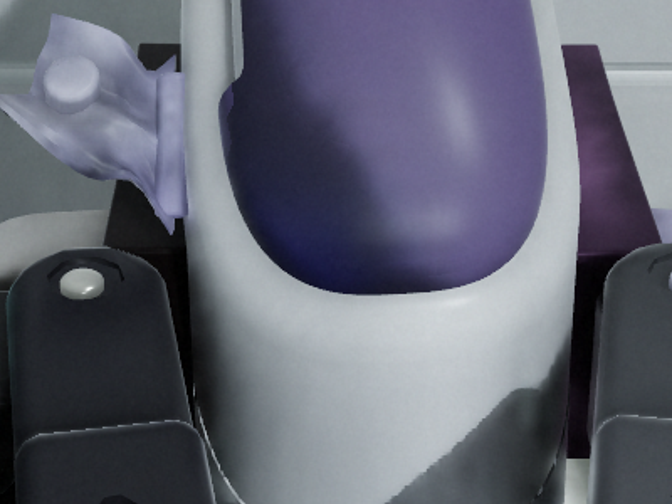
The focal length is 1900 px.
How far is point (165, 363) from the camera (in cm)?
13.1
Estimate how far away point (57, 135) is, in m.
0.141
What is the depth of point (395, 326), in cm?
13.0
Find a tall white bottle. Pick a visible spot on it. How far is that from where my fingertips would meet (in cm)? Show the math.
Where the fingertips would meet: at (369, 123), depth: about 18.7 cm
Tall white bottle: at (405, 155), depth: about 13.0 cm
Ahead = object depth - fingertip depth = 13.0 - 18.7 = -5.7 cm
Right of the fingertips: about 0.1 cm
Down from the fingertips: about 0.0 cm
Total distance = sqrt(ahead^2 + right^2 + down^2) = sqrt((-5.7)^2 + 0.1^2 + 0.0^2) = 5.7 cm
